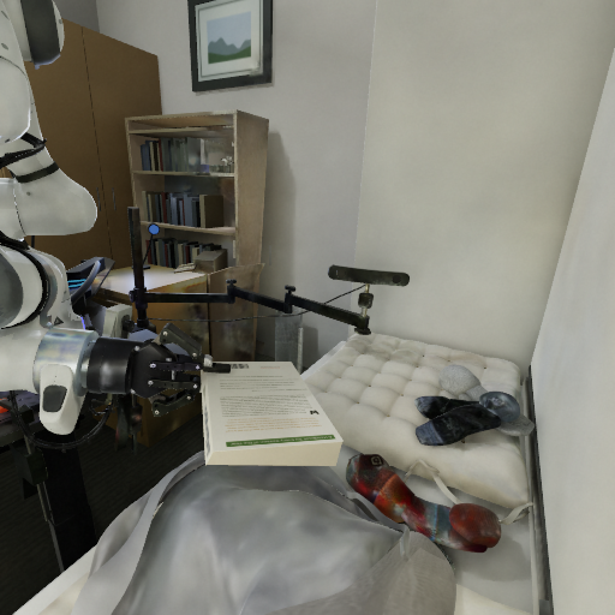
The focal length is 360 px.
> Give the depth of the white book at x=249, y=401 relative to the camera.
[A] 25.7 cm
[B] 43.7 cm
[B]
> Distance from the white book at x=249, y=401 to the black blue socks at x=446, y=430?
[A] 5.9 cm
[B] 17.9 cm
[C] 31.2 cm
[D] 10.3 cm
[C]
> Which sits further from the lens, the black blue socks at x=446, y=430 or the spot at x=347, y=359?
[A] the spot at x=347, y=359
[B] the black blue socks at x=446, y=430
[A]
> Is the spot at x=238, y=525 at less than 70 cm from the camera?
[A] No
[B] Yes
[B]
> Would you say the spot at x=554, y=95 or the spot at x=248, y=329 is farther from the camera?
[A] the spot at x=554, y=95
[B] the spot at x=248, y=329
[B]
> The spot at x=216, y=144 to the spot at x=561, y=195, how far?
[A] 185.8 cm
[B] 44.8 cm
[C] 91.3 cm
[A]
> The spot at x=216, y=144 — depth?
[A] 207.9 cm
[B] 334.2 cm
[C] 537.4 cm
[A]
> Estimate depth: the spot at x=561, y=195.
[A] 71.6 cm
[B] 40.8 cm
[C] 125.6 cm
[A]
